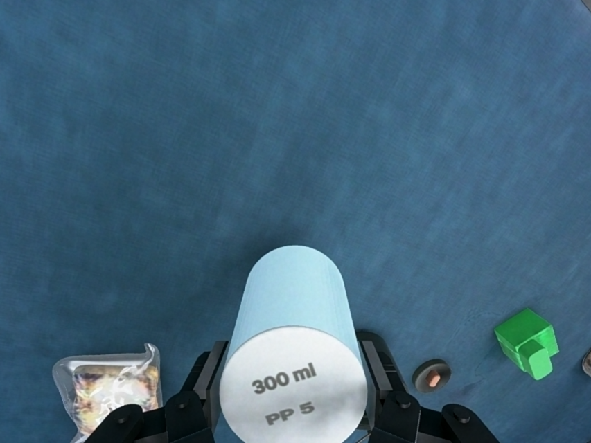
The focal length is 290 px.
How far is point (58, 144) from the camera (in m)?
0.226
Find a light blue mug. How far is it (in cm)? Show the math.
Pixel: (278, 382)
Edges: (230, 344), (357, 344)
Size in the image = 357 - 230 = 127 px
Actual size ≈ 5.7 cm
Depth = focal length · actual size / size in the image = 290 · 5.7 / 127 = 13.0 cm
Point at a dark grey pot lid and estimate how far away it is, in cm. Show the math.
Pixel: (422, 381)
Edges: (415, 387), (448, 365)
Size in the image = √((448 - 415)² + (387 - 365)²) = 40 px
Actual size ≈ 5.6 cm
Depth = focal length · actual size / size in the image = 290 · 5.6 / 40 = 40.6 cm
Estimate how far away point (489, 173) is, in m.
0.317
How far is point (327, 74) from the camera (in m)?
0.247
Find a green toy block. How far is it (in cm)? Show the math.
Pixel: (528, 347)
Edges: (510, 358), (553, 331)
Size in the image = √((553 - 510)² + (358 - 331)²) = 51 px
Actual size ≈ 7.1 cm
Depth = focal length · actual size / size in the image = 290 · 7.1 / 51 = 40.4 cm
